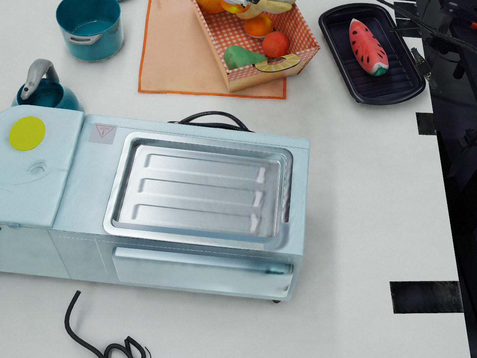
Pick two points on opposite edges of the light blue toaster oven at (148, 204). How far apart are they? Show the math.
Real size ≈ 22.5 cm
Edge pixels: (139, 286), (159, 121)
Size in the image = √((159 - 139)² + (286 - 121)²) = 166 px
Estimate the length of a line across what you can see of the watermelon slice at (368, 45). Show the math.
Real size ≈ 5.2 cm
Edge pixels: (354, 55), (377, 40)
Size in the image = √((377 - 354)² + (55 - 40)²) = 27 px
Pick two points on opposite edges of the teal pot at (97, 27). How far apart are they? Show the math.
Real size ≈ 11.6 cm
Edge pixels: (61, 33), (120, 12)
Size in the image = √((120 - 61)² + (33 - 12)²) = 63 px
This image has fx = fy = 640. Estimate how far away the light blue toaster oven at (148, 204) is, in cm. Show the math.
Depth = focal length × real size / size in the image = 640 × 22.5 / 166 = 86.7 cm
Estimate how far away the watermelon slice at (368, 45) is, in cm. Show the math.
Depth = focal length × real size / size in the image = 640 × 5.2 / 27 = 123.3 cm
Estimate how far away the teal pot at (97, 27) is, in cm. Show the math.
Depth = focal length × real size / size in the image = 640 × 11.6 / 63 = 117.8 cm
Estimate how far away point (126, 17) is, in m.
1.276
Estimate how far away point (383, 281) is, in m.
1.001
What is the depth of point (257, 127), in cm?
115.0
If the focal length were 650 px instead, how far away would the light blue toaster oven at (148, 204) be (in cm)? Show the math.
Depth = focal length × real size / size in the image = 650 × 22.5 / 166 = 88.1 cm
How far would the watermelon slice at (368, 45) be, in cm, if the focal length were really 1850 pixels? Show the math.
Depth = focal length × real size / size in the image = 1850 × 5.2 / 27 = 356.3 cm
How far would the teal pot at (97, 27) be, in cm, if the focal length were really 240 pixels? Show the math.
Depth = focal length × real size / size in the image = 240 × 11.6 / 63 = 44.2 cm
